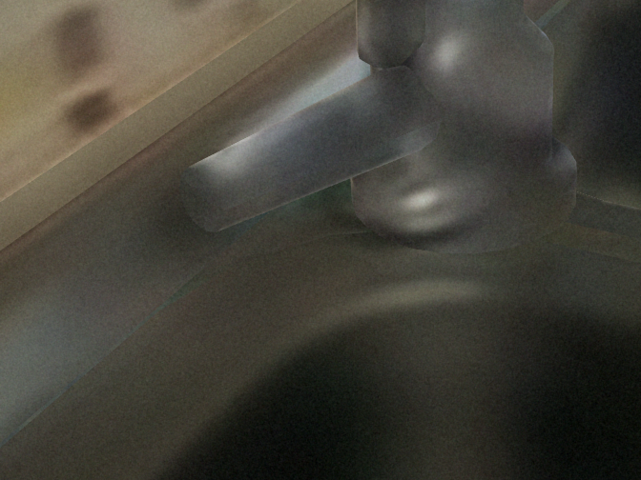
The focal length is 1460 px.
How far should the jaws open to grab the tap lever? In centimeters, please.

Something like 1.7 centimetres.

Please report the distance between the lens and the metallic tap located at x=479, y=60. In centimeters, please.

That's 31.5 centimetres.

